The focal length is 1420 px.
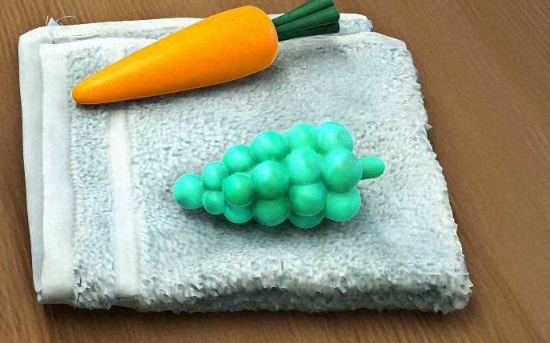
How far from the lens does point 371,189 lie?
0.607 metres

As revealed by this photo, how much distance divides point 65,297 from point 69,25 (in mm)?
171

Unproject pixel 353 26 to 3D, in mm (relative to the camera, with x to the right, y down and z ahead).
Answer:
(38, -70, 686)

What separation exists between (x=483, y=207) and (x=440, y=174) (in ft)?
0.112

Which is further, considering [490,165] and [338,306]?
[490,165]

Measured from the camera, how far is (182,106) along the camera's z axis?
2.038 ft

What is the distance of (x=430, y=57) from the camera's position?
706 millimetres

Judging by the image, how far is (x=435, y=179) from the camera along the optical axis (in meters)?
0.611

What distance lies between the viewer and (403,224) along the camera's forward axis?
590 mm

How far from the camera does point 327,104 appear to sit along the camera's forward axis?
0.637 metres

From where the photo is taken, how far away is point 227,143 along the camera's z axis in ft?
1.993

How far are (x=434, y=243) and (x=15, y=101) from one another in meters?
0.202

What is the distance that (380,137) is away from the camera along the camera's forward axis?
0.628 meters

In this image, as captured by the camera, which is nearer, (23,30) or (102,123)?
(102,123)

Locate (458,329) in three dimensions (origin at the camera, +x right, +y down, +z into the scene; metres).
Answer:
(0.075, 0.065, 0.584)

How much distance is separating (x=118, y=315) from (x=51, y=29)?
0.544 ft

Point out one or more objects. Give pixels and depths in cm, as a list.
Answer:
- green toy grapes (287, 167): 56.2 cm
- orange toy carrot (222, 34): 62.3 cm
